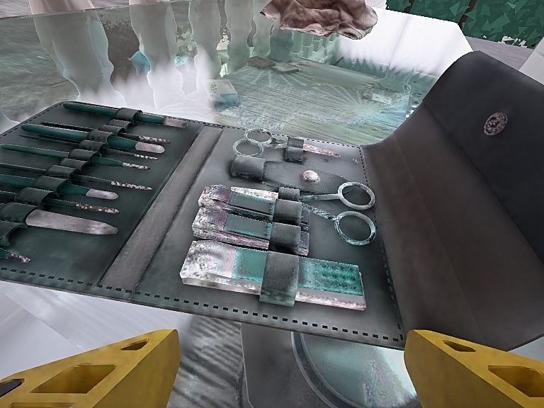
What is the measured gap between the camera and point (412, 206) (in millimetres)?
126

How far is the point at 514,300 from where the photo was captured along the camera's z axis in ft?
0.241

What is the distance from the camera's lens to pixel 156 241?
107 mm

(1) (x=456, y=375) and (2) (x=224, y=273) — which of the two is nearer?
(1) (x=456, y=375)

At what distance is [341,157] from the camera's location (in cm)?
16.4

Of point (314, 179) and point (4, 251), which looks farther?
point (314, 179)

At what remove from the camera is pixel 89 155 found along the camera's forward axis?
0.435 feet

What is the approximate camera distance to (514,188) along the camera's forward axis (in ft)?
0.269

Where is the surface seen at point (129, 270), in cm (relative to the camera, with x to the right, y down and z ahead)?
(-5.8, 2.7, 9.7)

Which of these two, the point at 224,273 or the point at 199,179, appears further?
the point at 199,179

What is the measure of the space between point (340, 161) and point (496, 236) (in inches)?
3.67

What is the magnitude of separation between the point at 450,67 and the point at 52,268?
0.208m

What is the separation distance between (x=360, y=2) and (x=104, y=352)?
0.622 metres

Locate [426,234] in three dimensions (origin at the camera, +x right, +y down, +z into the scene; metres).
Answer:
(0.072, 0.014, 0.112)

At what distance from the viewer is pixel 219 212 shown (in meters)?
0.105

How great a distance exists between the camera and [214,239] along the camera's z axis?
0.352 feet

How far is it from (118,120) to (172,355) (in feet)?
0.500
